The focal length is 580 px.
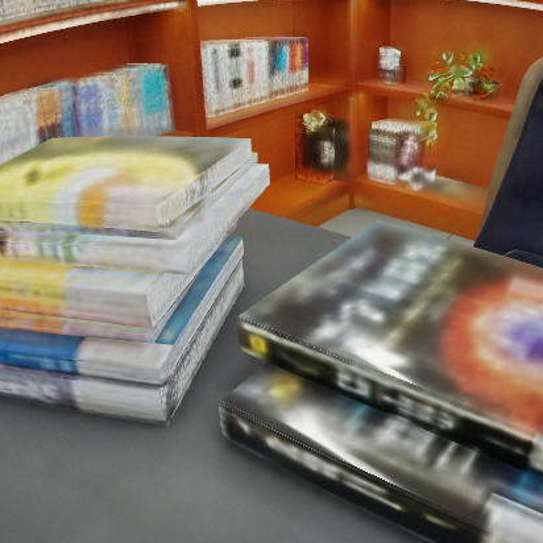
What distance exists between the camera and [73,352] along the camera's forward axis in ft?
1.080

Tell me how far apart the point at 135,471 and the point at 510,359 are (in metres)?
0.213

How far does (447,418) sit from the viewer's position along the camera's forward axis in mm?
265

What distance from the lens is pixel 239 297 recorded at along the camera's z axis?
1.507 ft

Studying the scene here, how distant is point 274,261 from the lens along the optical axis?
0.510 meters

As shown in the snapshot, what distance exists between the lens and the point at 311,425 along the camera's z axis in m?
0.289

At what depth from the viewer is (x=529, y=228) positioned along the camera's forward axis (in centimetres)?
72.5

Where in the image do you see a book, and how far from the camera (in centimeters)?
(494, 380), 27.3 centimeters

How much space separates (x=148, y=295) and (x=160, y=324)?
2.5 centimetres

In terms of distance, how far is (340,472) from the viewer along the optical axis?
0.267m

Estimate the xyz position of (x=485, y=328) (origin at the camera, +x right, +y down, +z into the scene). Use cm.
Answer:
(12.0, 3.0, 31.3)

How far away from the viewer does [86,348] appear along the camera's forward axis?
332 mm

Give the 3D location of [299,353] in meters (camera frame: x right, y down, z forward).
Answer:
(0.015, 0.045, 0.314)

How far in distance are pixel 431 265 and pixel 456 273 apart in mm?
18
